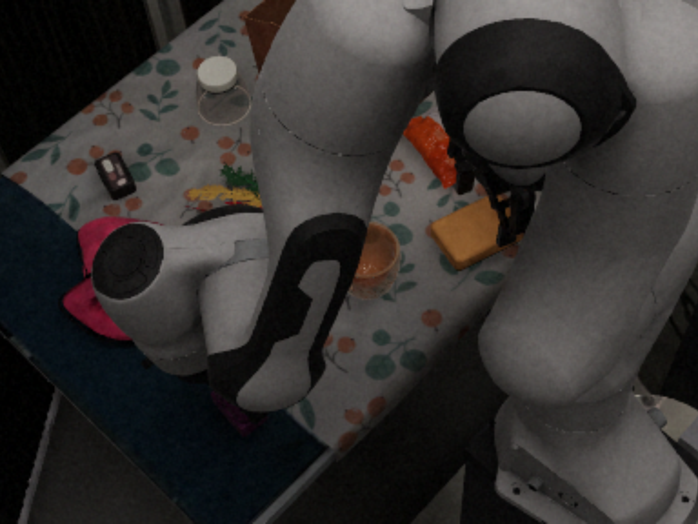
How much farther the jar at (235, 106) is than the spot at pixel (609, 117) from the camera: 0.84 m.
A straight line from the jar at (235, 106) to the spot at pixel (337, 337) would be 0.37 m long.
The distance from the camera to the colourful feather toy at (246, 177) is 1.43 m.
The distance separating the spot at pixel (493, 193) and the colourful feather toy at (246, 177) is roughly 0.34 m.
